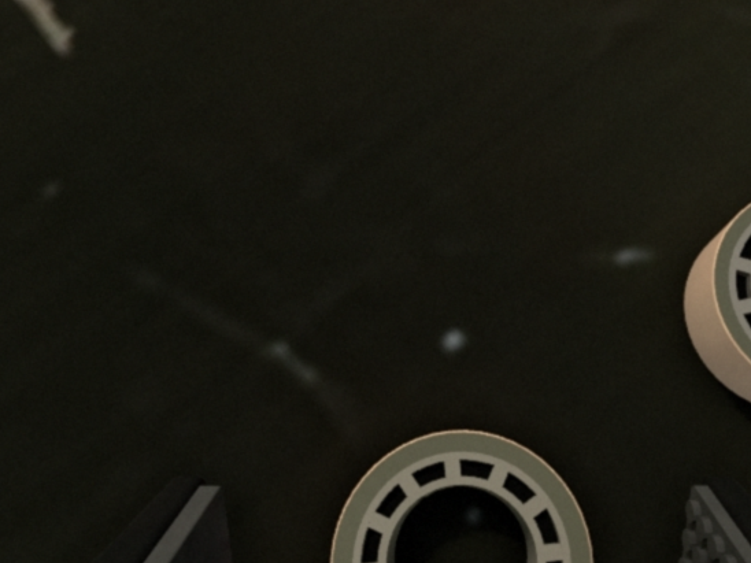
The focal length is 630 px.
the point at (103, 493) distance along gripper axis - 1.8 centimeters.
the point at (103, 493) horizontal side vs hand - Left.
